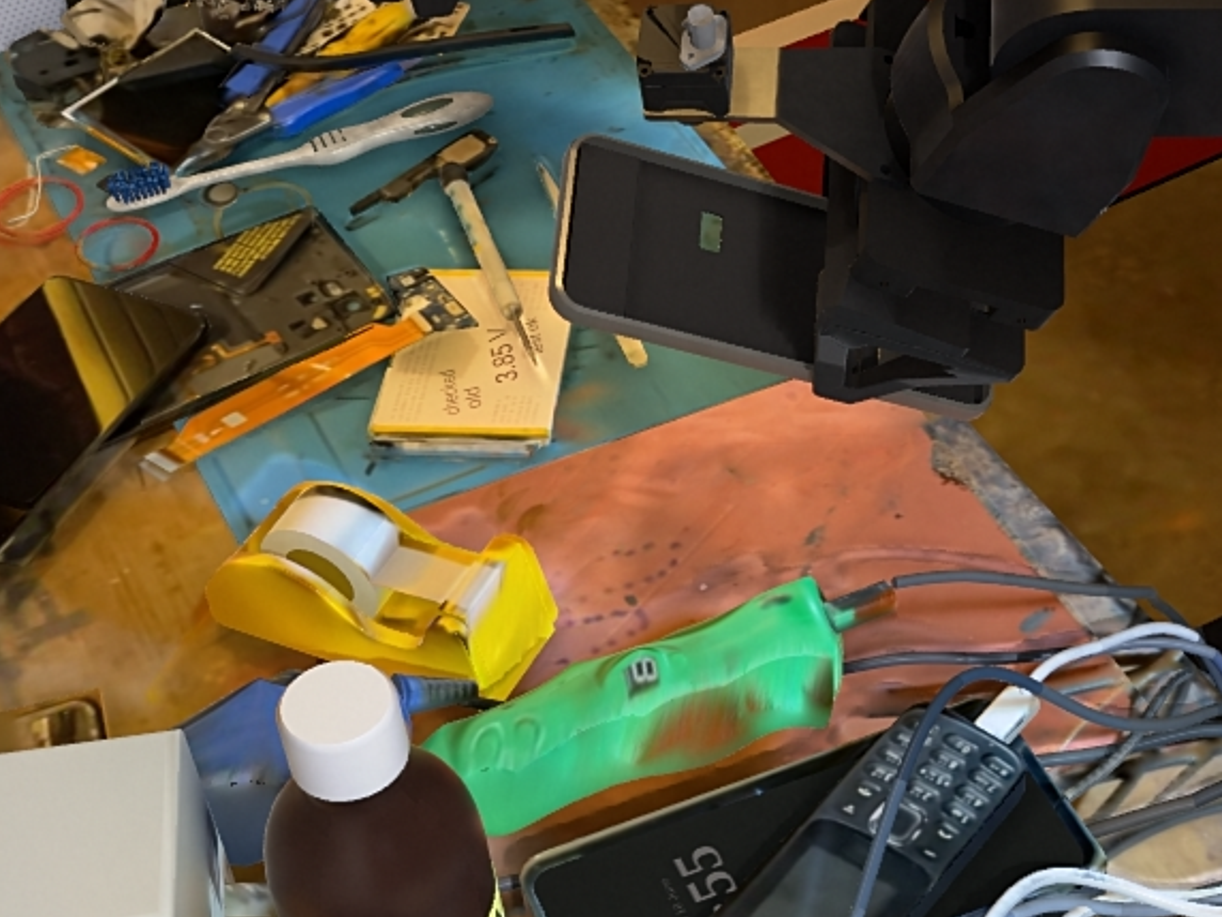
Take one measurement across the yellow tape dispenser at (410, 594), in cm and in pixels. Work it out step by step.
Real span ≈ 10.6 cm
Opposite edges: (243, 544), (550, 636)
Span in the image = √((550 − 243)² + (636 − 544)²) = 320 px
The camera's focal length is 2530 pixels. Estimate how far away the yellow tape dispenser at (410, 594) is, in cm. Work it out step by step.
Distance = focal length × real span / span in the image = 2530 × 10.6 / 320 = 83.8 cm
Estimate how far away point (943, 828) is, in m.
0.753
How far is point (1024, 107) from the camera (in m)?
0.684
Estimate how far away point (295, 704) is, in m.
0.606
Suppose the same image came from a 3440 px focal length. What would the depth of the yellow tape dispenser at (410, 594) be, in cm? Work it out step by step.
Distance = focal length × real span / span in the image = 3440 × 10.6 / 320 = 114.0 cm
